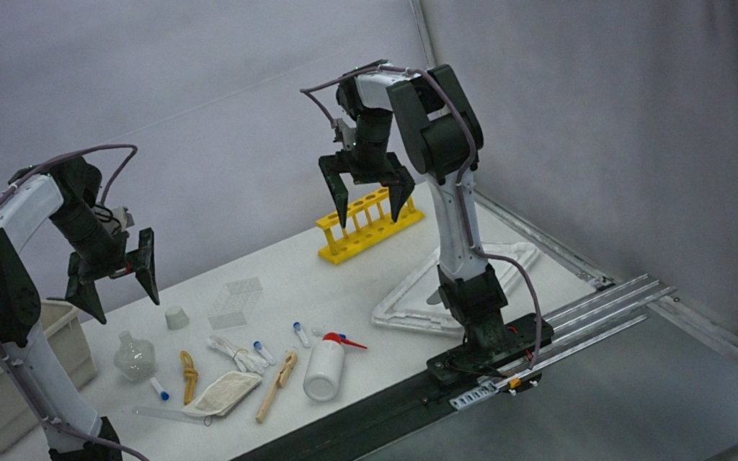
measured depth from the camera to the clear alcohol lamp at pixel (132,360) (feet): 5
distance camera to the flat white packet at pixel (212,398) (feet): 5
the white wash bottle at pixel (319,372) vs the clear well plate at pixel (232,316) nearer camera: white wash bottle
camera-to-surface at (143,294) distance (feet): 7
